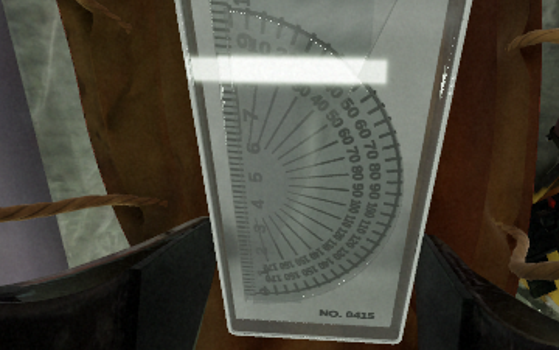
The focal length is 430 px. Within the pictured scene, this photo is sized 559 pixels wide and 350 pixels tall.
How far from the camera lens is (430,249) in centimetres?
11.5

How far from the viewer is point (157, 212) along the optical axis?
19.4 centimetres

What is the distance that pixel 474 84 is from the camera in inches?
9.37

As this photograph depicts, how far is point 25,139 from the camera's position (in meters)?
0.532

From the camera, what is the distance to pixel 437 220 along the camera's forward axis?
29.5 cm

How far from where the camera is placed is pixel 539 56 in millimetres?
132

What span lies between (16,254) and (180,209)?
35.8 centimetres

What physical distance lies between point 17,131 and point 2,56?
7.2 centimetres

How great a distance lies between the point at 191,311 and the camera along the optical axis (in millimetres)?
127

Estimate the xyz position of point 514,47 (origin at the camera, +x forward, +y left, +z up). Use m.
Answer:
(0.146, -0.085, 0.045)

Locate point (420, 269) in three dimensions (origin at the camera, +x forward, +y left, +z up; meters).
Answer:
(0.130, -0.047, -0.031)

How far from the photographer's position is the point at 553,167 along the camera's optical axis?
0.375m

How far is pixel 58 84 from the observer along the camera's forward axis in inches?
18.05

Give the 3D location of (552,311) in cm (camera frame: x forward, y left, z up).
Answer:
(40.4, -30.1, -14.9)
